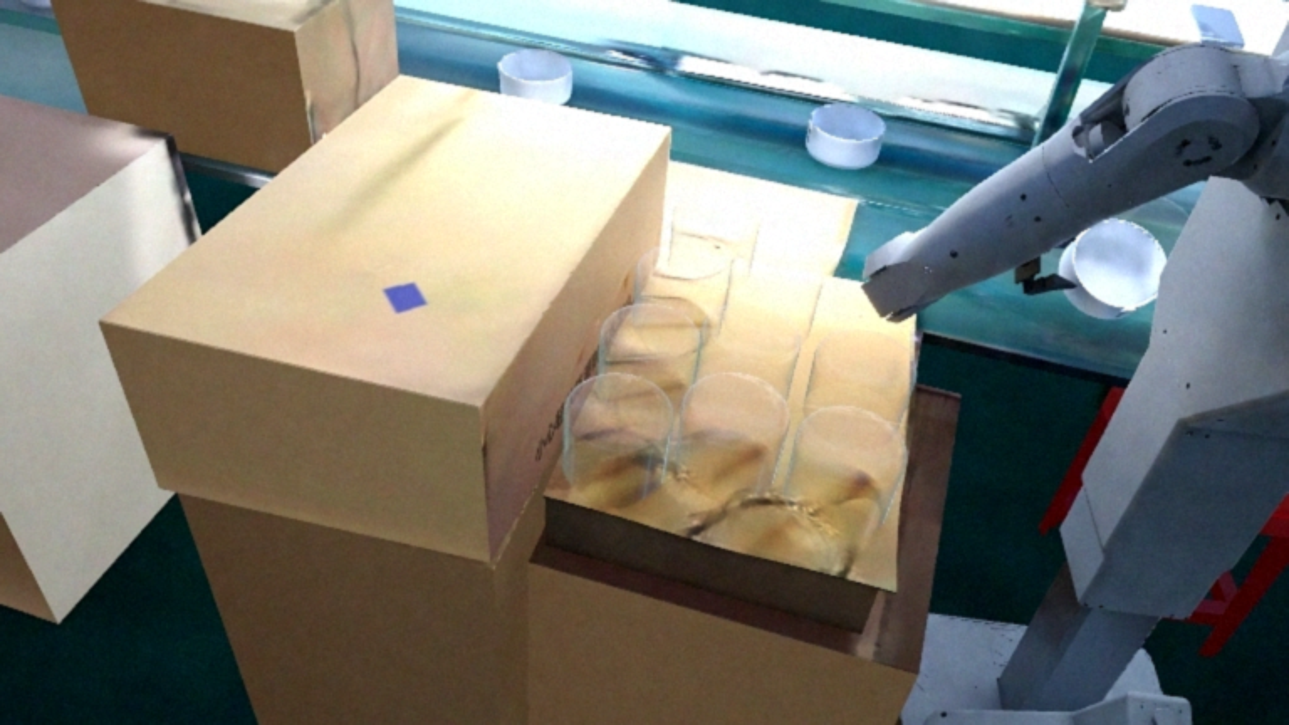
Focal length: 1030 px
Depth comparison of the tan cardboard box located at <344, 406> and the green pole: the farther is the green pole.
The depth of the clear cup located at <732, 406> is 1.5 m.
